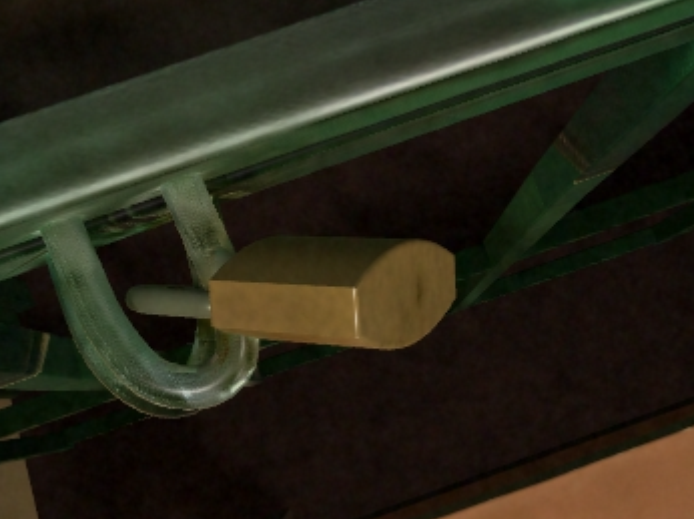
<question>Depth of the brass padlock at (x=303, y=271) from the viewer, in meters?</question>
<answer>Approx. 0.190 meters</answer>
<question>How far apart are the brass padlock at (x=303, y=271) and the point at (x=249, y=271) in real space, point to point, in meters?</question>
<answer>Approx. 0.011 meters</answer>
<question>Given 0.7 meters, is the point at (x=127, y=491) nearer the camera than that?</question>
<answer>No</answer>
